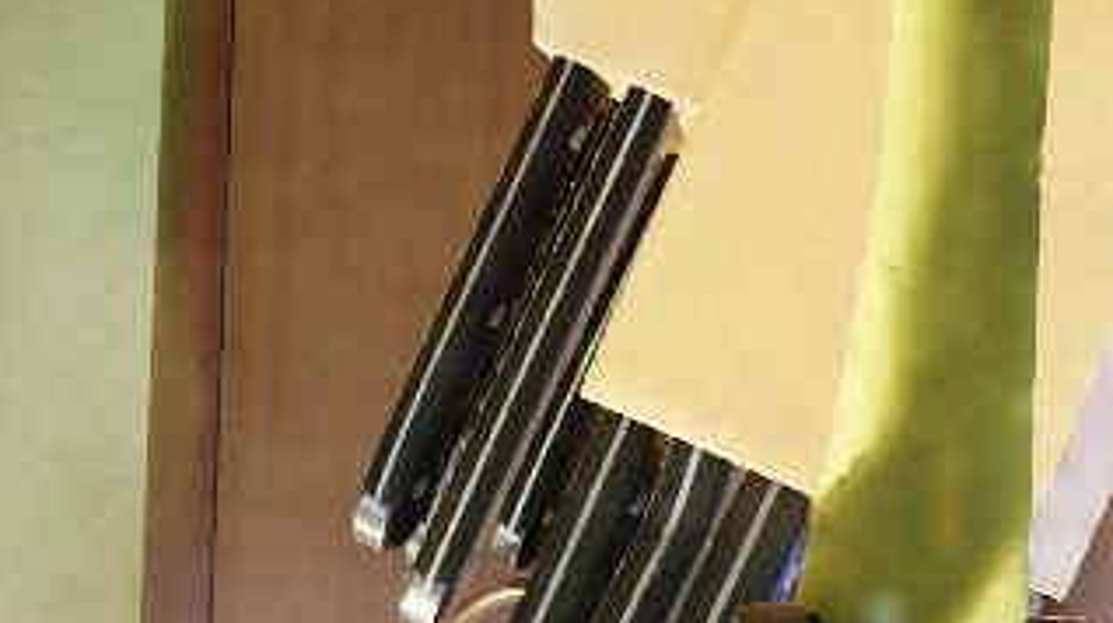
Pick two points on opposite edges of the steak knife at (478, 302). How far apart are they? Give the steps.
Physical span: about 10.4 cm
Edges: (373, 545), (582, 63)
Span in pixels = sqrt((582 - 373)^2 + (545 - 63)^2) = 525 px
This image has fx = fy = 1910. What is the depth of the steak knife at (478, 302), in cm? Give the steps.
Depth = focal length * physical span / span in pixels = 1910 * 10.4 / 525 = 37.8 cm
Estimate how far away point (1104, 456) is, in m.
0.40
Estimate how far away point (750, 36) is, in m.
0.36
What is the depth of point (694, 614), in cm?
35.7
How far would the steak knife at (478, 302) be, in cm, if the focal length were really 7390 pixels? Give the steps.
Depth = focal length * physical span / span in pixels = 7390 * 10.4 / 525 = 146.4 cm
